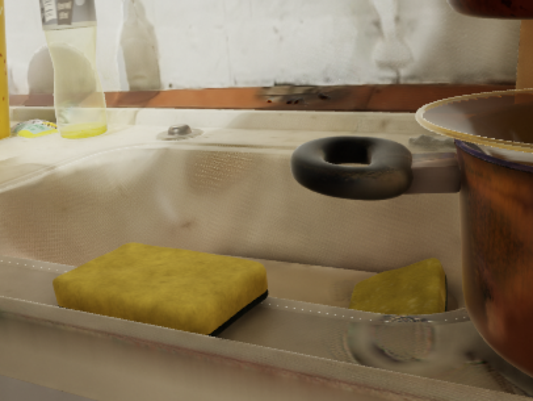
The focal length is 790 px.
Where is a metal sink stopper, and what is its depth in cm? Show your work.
Position in the image: (172, 130)
Edge pixels: (156, 135), (200, 128)
Size in pixels = sqrt((200 - 156)**2 + (135 - 128)**2) = 45 px
Actual size ~ 5.1 cm
Distance from the camera = focal length * actual size / size in pixels = 790 * 5.1 / 45 = 89.5 cm
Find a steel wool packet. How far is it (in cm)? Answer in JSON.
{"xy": [29, 128], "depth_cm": 97.0}
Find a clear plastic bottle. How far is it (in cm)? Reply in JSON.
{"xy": [89, 108], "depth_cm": 90.5}
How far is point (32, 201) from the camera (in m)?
0.748
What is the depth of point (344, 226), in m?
0.738
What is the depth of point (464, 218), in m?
0.355
